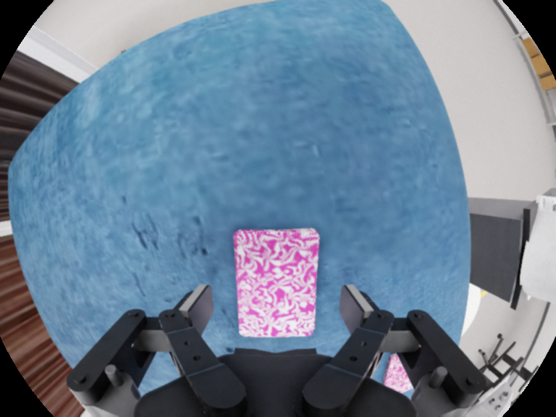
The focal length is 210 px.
(1) camera to pixel (x=232, y=129) distance pls
(Unit: cm)
Solution: 14.0 cm
(2) From where this photo was taken, how far away is pixel (x=108, y=124) (cm)?
Solution: 13.6 cm
(3) How much distance separates the camera from pixel (x=63, y=127) (cm)?
Solution: 13.3 cm
(4) What's the camera's distance to pixel (x=219, y=225) (cm)?
Solution: 14.4 cm
(5) Which is closer: pixel (x=430, y=136), pixel (x=287, y=394)?
Solution: Pixel (x=287, y=394)
(6) Pixel (x=305, y=245) — depth (cm)?
Solution: 14.1 cm
(7) how far is pixel (x=287, y=394) from pixel (x=219, y=225) in real life
(Unit: cm)
Solution: 11.7 cm
